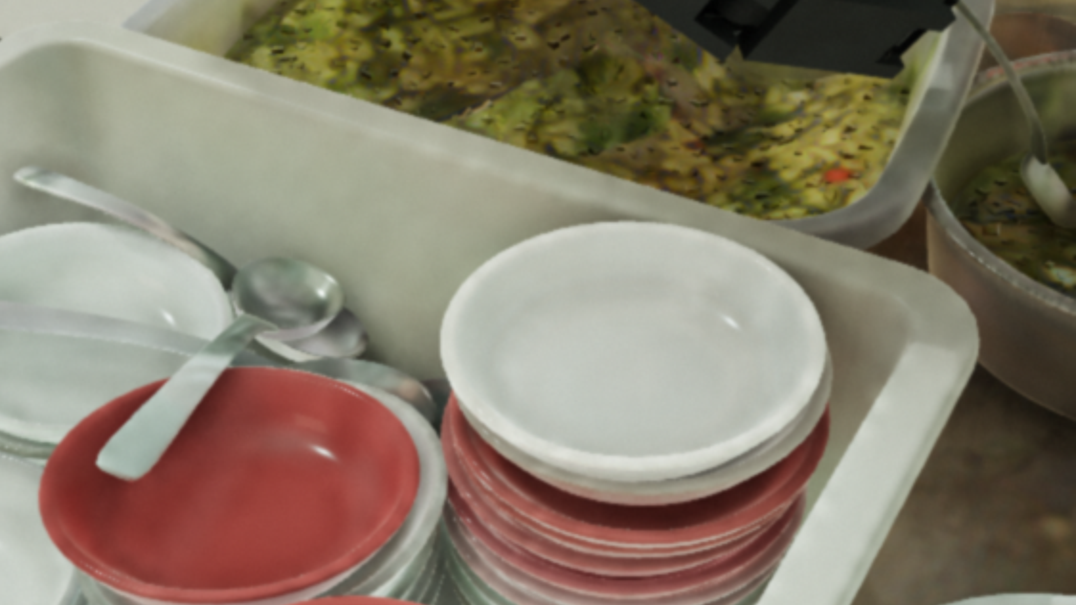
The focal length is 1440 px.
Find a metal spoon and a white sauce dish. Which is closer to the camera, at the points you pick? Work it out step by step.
Metal spoon: at (1059, 201), depth ~ 46.7 cm
White sauce dish: at (577, 307), depth ~ 38.8 cm
Compare the depths: 38.8 < 46.7
Closer: white sauce dish
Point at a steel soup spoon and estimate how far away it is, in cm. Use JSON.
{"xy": [269, 282], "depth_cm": 46.7}
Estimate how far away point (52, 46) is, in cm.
48.4
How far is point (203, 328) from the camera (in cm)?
45.5
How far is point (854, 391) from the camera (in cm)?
38.6
